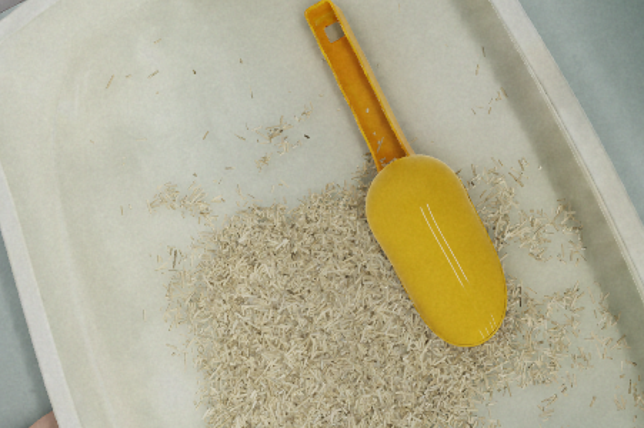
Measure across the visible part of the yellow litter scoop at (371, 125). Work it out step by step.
Actual size ≈ 23.9 cm
Edges: (306, 8), (490, 338)
Apparent size = √((490 - 306)² + (338 - 8)²) = 378 px
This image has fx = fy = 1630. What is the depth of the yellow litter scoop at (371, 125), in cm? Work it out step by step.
Distance = focal length × actual size / apparent size = 1630 × 23.9 / 378 = 103.1 cm
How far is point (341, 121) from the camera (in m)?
1.011
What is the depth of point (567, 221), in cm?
96.5
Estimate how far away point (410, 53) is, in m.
1.016
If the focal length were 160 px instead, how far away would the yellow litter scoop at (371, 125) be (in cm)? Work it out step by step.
Distance = focal length × actual size / apparent size = 160 × 23.9 / 378 = 10.1 cm
